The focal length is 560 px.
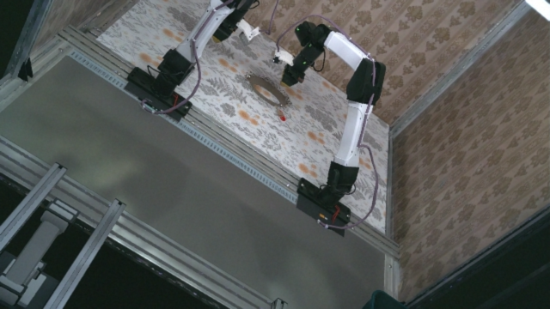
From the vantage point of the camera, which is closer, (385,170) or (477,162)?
(477,162)

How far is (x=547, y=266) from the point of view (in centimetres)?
275.4

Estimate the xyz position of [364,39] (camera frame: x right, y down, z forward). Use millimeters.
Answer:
(365, -466, 2285)

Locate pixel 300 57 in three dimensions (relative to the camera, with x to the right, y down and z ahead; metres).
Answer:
(0.084, -0.319, 1.856)

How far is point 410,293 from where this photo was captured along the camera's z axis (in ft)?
5.421

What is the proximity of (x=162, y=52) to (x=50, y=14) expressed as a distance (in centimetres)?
44.8

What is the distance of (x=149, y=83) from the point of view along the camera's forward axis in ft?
5.398

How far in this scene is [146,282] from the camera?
7.097 feet

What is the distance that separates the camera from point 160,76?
1606mm

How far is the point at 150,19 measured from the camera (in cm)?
189.4

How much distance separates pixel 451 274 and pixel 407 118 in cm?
101.9

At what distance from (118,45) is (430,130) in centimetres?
120.9

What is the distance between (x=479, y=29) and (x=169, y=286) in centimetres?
156.8

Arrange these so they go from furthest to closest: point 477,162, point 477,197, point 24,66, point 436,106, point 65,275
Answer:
point 436,106
point 477,162
point 477,197
point 24,66
point 65,275

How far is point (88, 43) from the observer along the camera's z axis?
5.344 feet

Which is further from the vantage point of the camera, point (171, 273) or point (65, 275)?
point (171, 273)

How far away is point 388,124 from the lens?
248.1 cm

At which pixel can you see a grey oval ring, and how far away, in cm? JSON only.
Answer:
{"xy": [281, 98], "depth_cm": 204.4}
